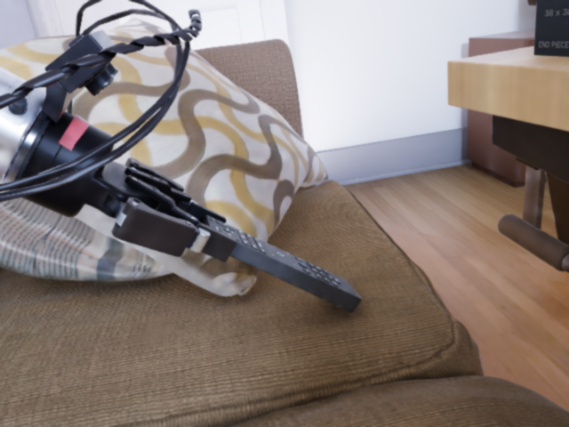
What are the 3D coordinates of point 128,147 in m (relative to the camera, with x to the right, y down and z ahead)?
(-0.090, -0.038, 0.279)

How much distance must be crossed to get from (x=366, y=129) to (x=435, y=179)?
397mm

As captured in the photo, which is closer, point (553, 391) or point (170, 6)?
point (553, 391)

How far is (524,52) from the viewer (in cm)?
32.8

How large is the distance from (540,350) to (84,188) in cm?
109.9

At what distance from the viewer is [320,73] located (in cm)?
217.3

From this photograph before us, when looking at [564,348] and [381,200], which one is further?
[381,200]

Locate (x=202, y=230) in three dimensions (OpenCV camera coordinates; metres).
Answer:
(-0.068, 0.014, 0.399)

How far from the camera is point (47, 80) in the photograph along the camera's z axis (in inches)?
9.74

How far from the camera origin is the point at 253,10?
6.745 feet

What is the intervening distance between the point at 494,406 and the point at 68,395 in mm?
364

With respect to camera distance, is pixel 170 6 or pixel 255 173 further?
pixel 170 6

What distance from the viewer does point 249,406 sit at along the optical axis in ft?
1.40

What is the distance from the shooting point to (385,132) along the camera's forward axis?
231.9 centimetres

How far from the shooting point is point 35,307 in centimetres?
60.4

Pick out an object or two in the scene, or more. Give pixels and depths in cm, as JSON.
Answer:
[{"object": "dark grey remote", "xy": [254, 257], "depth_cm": 43.4}]

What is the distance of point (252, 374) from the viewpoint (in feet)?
1.44

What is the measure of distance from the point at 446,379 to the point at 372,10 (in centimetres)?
199.2
